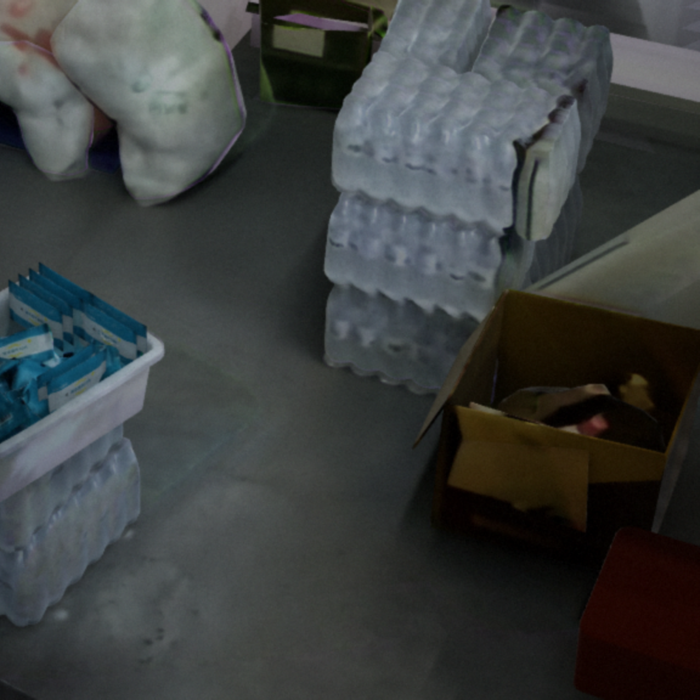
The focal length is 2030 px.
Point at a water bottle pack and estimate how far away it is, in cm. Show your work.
Pixel: (466, 264)
Edges: (326, 234), (521, 284)
Apparent size = √((521 - 326)² + (284 - 234)²) = 201 px
True size ≈ 40.3 cm
Depth = focal length × true size / apparent size = 2030 × 40.3 / 201 = 407.0 cm
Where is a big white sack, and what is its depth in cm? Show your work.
Pixel: (126, 66)
Edges: (100, 112), (227, 43)
Apparent size = √((227 - 100)² + (112 - 43)²) = 145 px
True size ≈ 33.4 cm
Depth = focal length × true size / apparent size = 2030 × 33.4 / 145 = 467.6 cm
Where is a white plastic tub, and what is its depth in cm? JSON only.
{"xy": [128, 394], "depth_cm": 346.9}
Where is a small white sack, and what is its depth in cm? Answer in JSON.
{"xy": [27, 79], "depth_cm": 468.1}
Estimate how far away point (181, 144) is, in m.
4.635
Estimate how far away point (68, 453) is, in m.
3.422
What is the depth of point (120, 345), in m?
3.451
